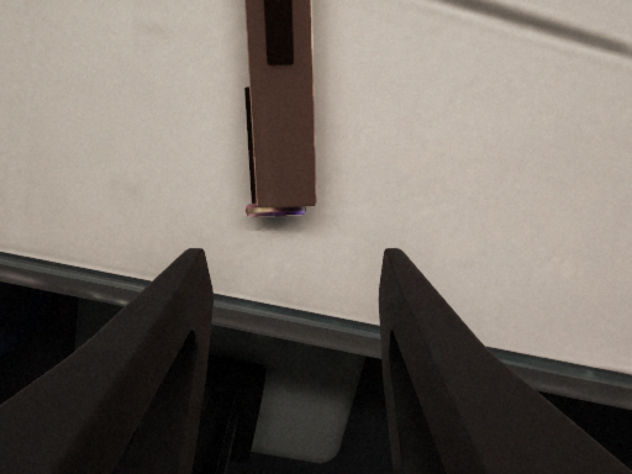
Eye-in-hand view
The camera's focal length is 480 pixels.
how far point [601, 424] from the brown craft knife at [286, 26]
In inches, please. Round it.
48 in.
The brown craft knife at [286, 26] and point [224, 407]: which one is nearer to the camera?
The brown craft knife at [286, 26].
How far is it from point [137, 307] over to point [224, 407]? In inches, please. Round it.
25 in.
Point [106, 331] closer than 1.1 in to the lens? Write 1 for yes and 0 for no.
0
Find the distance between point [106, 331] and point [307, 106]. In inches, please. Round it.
3 in.
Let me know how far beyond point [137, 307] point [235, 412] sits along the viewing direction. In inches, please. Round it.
24 in.
